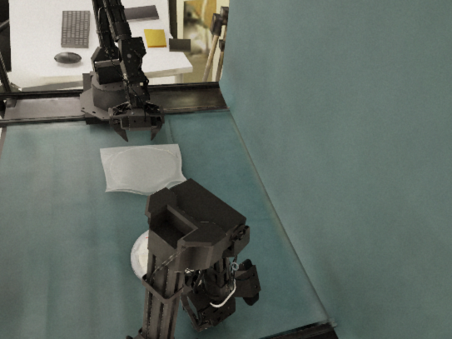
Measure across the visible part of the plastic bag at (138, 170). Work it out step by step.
Real size ≈ 21.0 cm
Edge pixels: (104, 172), (181, 168)
Size in pixels = √((181 − 104)² + (172 − 168)²) = 77 px
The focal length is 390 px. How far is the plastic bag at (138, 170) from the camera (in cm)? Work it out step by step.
Distance from the camera = focal length × real size / size in pixels = 390 × 21.0 / 77 = 106.4 cm
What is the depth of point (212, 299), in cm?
60.2
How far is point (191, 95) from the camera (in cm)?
146.5
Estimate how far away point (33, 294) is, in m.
0.822
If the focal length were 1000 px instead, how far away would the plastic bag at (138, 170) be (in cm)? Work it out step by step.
Distance from the camera = focal length × real size / size in pixels = 1000 × 21.0 / 77 = 272.7 cm
